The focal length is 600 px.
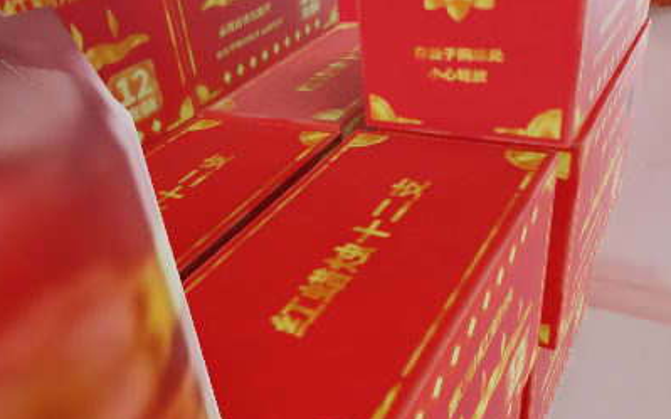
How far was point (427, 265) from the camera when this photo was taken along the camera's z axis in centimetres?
13.7

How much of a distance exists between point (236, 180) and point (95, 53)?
60mm

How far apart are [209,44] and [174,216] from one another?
9.5cm

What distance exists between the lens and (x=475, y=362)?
13.9 centimetres

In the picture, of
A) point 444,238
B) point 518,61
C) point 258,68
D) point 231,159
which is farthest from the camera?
point 258,68

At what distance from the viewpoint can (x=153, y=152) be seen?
8.26 inches

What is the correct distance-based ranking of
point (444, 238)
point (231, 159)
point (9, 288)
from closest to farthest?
point (9, 288) → point (444, 238) → point (231, 159)

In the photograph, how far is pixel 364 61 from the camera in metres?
0.19

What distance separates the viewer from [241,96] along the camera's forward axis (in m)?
0.25

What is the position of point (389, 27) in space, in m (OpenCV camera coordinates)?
(0.015, -0.054, 0.184)

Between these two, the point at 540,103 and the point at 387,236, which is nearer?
the point at 387,236

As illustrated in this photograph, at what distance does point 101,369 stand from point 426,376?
0.236 ft

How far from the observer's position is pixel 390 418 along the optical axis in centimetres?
10.2

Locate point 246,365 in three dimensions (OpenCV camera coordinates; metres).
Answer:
(-0.017, 0.031, 0.115)

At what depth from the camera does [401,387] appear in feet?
0.35

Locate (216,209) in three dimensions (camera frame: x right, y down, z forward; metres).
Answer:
(-0.034, 0.000, 0.170)

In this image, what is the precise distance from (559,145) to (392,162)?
0.04 m

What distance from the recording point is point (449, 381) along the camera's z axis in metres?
0.12

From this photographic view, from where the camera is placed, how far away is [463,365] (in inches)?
5.12

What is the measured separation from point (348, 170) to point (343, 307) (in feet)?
0.20

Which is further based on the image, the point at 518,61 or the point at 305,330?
the point at 518,61

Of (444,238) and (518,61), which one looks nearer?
(444,238)

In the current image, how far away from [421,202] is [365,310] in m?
0.04
